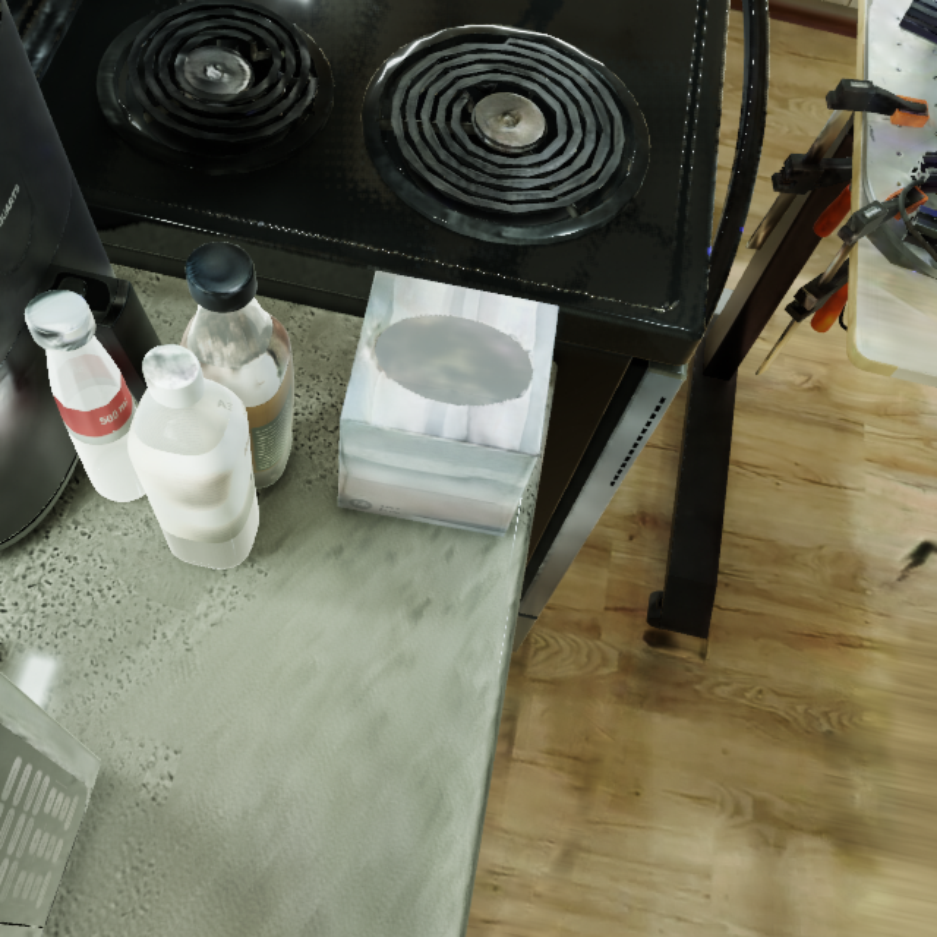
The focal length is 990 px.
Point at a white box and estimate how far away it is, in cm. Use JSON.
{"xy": [420, 368], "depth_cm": 60.6}
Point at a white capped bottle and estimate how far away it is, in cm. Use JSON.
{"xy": [182, 458], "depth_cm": 51.9}
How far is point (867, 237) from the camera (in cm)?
93.6
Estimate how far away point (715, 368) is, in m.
1.68
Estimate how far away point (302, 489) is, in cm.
69.8
